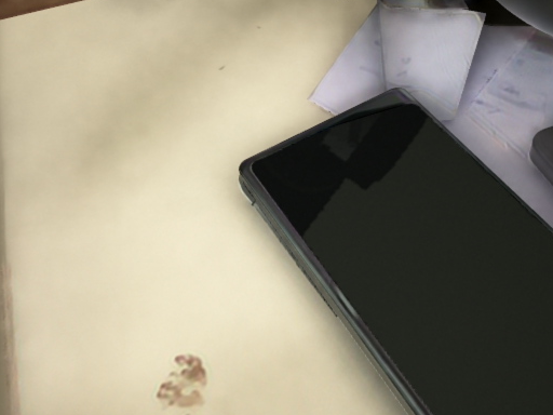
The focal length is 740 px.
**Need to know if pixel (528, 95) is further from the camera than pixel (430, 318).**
yes

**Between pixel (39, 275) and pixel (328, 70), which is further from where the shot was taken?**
pixel (328, 70)

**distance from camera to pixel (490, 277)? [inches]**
9.6

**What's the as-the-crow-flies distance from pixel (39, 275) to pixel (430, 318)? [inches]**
5.6

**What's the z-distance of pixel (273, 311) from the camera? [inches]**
10.2

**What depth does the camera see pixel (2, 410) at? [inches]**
9.5

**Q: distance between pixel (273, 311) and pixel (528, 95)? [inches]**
5.9

